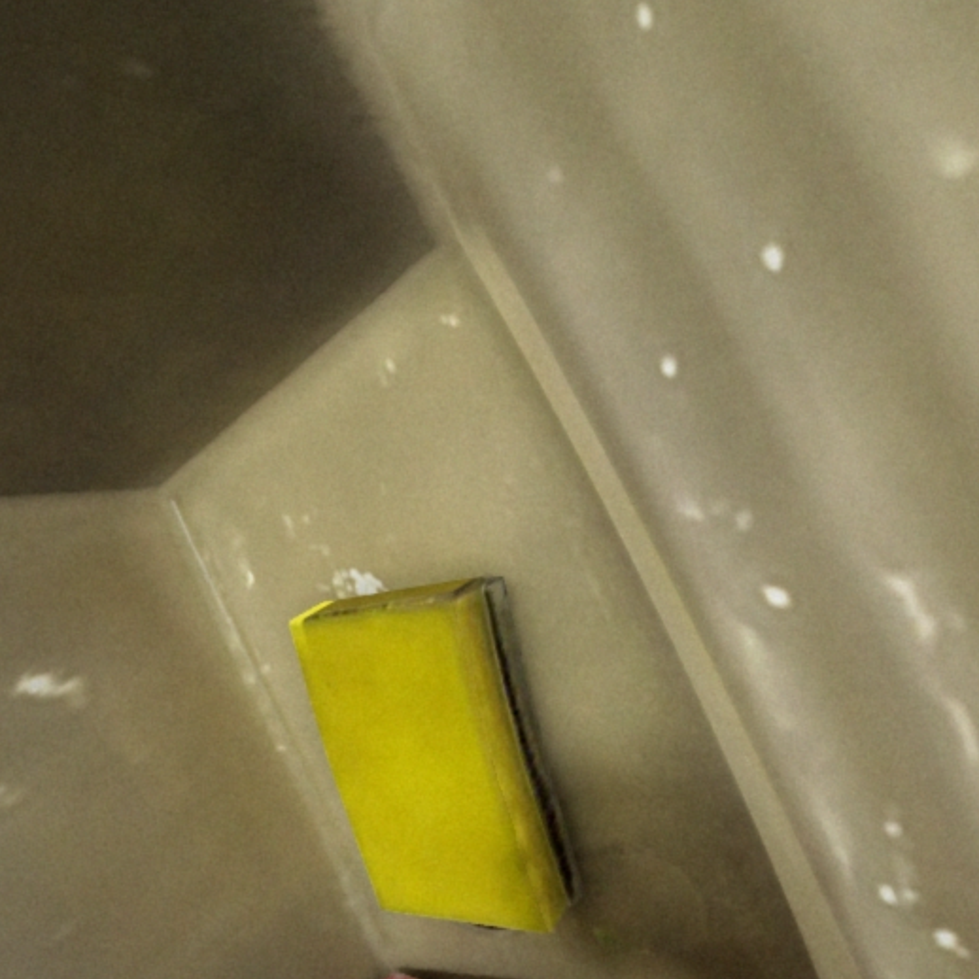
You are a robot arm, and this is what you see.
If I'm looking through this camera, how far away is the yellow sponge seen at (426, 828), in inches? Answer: 12.7 in.
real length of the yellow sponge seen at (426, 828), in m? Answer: Around 0.121 m, longest side.
